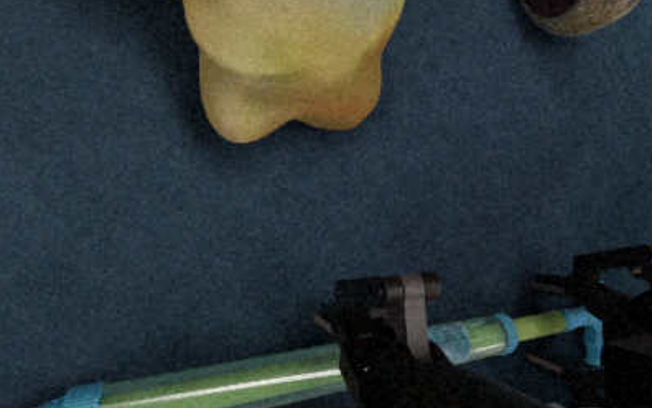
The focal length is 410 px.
The blue yellow toy at (x=188, y=403) lies at roughly 216 mm from the camera.
The z-distance from the camera to pixel (x=491, y=73) is 315 mm.
Along the optical axis, pixel (x=130, y=247) lies beyond pixel (x=526, y=398) by 129 mm.
Measured from the camera, the closer of pixel (x=229, y=305) and pixel (x=484, y=28) is pixel (x=229, y=305).
